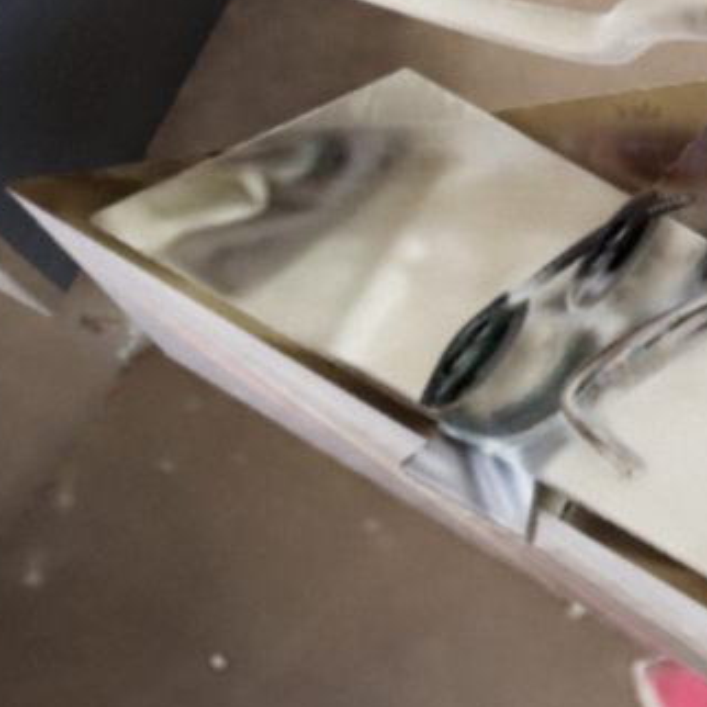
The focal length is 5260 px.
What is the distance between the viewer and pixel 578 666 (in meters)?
2.292

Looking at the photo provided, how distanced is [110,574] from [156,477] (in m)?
0.047

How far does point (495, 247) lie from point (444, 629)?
44.7cm

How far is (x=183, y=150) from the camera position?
2343mm

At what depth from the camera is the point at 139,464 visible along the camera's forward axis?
2.326m

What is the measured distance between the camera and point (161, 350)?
7.652 feet

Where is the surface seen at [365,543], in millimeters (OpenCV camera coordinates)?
(5, 83, 2310)

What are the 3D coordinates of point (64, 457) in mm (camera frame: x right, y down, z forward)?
(-127, 46, 2331)

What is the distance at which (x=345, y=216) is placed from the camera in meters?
1.889

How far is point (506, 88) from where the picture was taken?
233.0cm

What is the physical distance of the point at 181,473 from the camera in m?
2.324

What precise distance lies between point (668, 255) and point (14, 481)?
53.3 cm

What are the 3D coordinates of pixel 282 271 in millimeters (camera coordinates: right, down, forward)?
(-26, -30, 1887)

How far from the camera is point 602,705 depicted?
2288mm

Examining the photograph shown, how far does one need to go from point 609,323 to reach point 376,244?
0.089 meters

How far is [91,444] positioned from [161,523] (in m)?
0.047

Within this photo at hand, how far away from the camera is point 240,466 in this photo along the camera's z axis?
232.1cm
